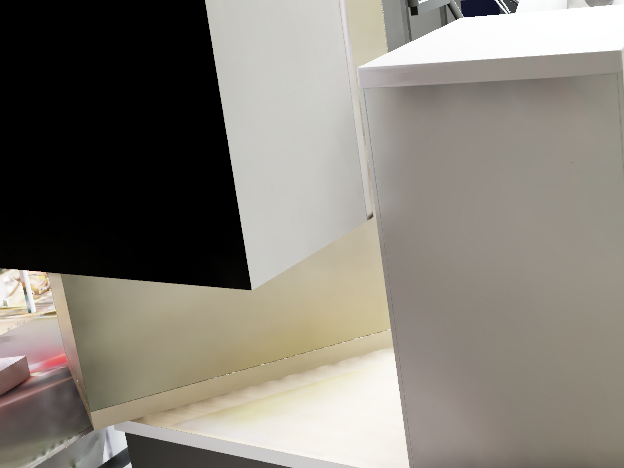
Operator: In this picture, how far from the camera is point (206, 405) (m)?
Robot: roughly 2.19 m
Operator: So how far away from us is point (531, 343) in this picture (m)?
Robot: roughly 1.60 m
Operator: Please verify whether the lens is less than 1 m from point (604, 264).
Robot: no
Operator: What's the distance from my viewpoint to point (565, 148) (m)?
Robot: roughly 1.48 m
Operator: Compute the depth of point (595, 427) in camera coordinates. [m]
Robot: roughly 1.60 m
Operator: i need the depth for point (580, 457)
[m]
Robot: roughly 1.62 m
